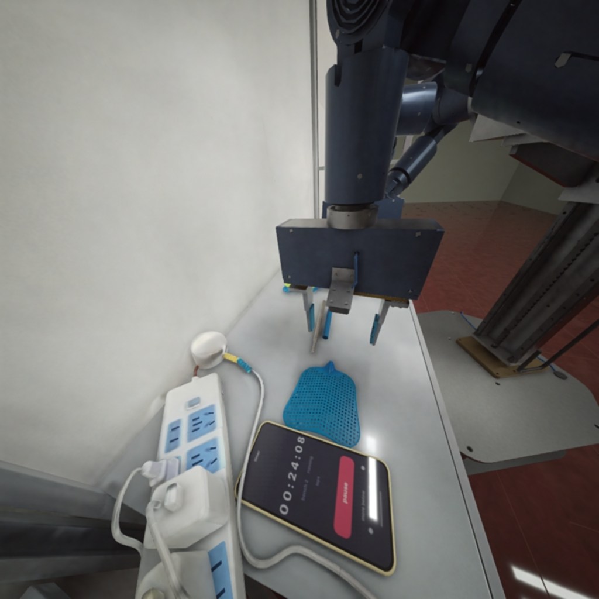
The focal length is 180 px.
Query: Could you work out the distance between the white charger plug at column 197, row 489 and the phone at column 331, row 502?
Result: 13.5 cm.
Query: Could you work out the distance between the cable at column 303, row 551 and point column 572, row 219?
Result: 82.8 cm.
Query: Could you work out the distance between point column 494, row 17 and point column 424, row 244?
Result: 11.7 cm.
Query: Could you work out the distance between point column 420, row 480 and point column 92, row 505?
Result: 35.7 cm.
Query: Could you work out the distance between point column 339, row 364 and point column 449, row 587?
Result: 21.6 cm.
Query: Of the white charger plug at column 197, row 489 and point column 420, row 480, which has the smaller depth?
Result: The white charger plug at column 197, row 489.
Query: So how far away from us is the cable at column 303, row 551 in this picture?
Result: 15.9 cm.
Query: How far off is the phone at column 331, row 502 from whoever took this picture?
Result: 18.1 cm.
